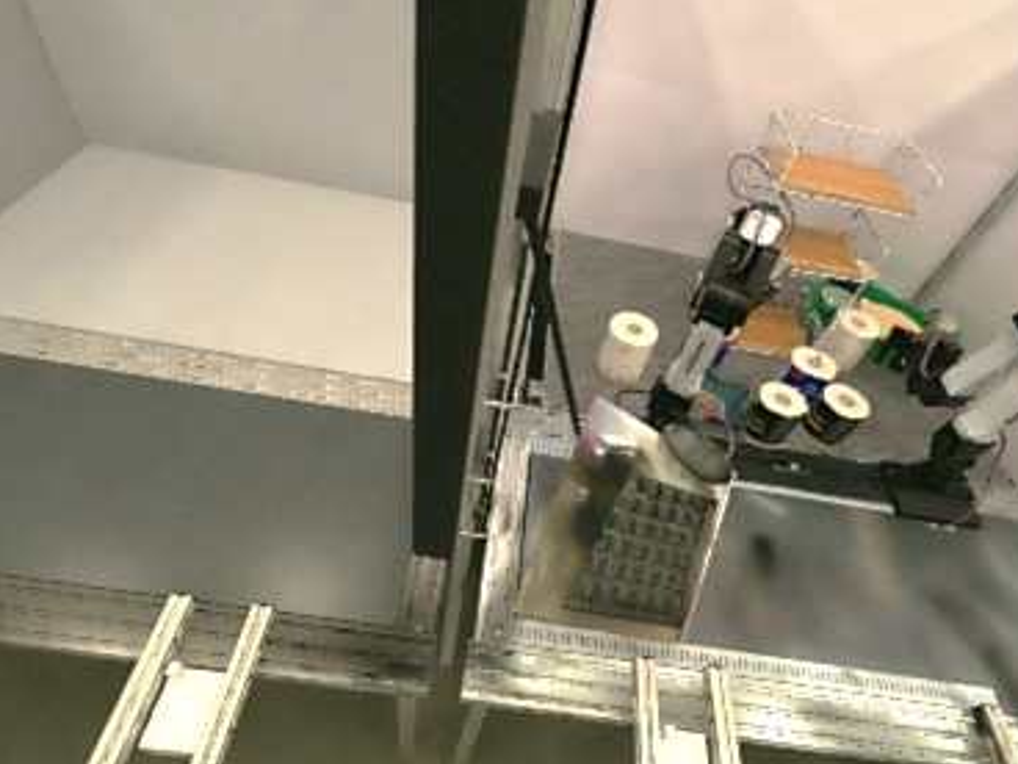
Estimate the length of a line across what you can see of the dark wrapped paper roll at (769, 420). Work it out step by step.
Real span ≈ 14.2 cm
Endpoints: (755, 443), (792, 387)
Span in pixels = √((792 − 755)² + (443 − 387)²) = 67 px
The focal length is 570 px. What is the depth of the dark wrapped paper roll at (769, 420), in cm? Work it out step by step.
Distance = focal length × real span ÷ span in pixels = 570 × 14.2 ÷ 67 = 120.8 cm
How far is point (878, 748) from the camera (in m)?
0.886
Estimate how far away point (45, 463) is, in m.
0.967
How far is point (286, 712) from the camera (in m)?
1.467
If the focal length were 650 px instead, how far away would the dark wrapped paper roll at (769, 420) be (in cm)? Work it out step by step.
Distance = focal length × real span ÷ span in pixels = 650 × 14.2 ÷ 67 = 137.8 cm
